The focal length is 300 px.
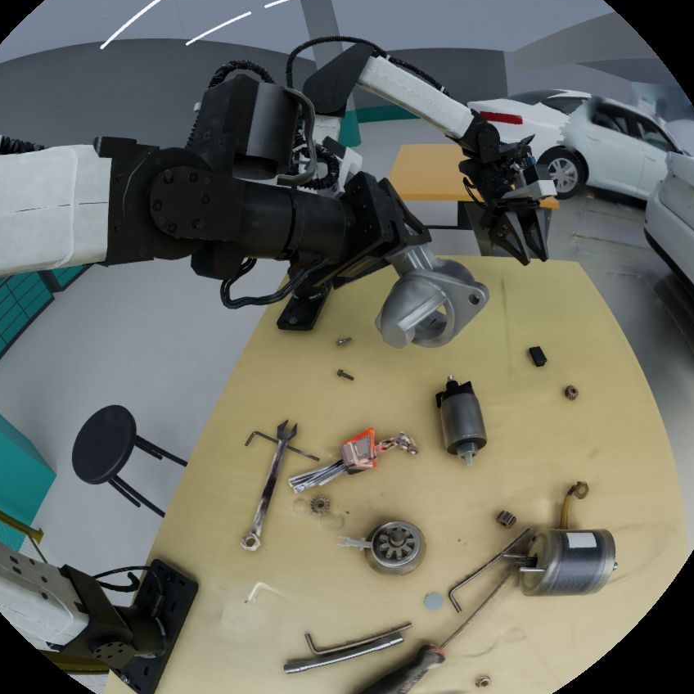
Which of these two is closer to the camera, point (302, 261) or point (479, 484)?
point (302, 261)

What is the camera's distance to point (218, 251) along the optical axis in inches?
6.51

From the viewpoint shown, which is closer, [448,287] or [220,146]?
[220,146]

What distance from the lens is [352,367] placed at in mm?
446

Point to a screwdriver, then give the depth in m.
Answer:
(425,648), 0.164 m

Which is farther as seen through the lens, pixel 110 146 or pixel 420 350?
pixel 420 350

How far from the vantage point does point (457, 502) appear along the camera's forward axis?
285 mm

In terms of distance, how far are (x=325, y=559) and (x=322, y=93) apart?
0.562m

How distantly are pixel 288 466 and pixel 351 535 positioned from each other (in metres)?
0.118

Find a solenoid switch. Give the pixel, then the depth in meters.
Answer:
(463,435), 0.292 meters

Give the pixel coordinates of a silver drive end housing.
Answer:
(450,286)

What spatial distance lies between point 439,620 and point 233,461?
0.315 metres

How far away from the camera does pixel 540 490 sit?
0.879 ft

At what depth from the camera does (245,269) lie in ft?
0.681

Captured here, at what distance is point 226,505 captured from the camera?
31.1cm

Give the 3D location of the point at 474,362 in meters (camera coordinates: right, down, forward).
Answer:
(0.190, 0.024, 0.417)

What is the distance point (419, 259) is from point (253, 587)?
392 millimetres

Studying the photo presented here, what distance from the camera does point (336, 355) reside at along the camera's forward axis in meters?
0.468

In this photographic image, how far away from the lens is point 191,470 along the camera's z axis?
0.348m

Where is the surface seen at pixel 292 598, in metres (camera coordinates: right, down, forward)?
(-0.050, 0.264, 0.229)
